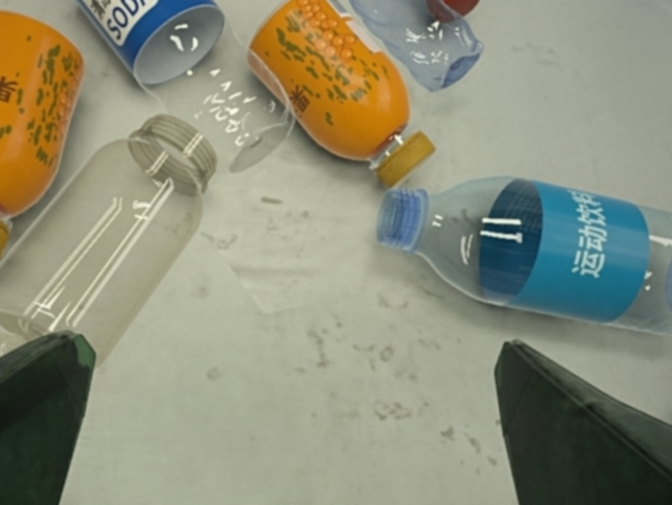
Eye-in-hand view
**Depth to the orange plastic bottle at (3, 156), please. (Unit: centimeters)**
33.8

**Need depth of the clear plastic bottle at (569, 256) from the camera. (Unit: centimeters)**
39.4

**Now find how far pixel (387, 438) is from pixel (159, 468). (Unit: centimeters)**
12.3

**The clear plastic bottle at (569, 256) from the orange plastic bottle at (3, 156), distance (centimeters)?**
28.9

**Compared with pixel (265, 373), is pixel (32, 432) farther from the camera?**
No

